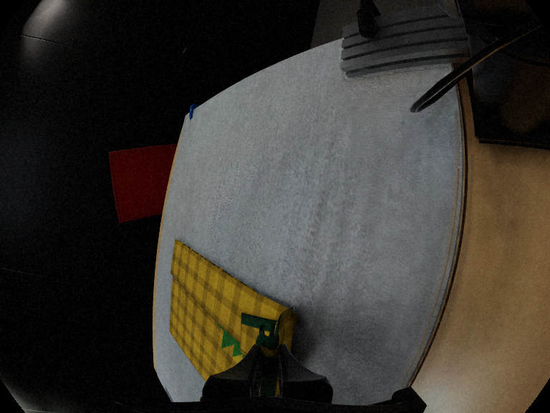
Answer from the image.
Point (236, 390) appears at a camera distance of 7.6 centimetres.
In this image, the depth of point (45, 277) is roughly 52.0 centimetres.
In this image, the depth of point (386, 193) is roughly 17.8 centimetres.
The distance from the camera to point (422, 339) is 12.9 centimetres.
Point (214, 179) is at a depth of 39.4 centimetres.
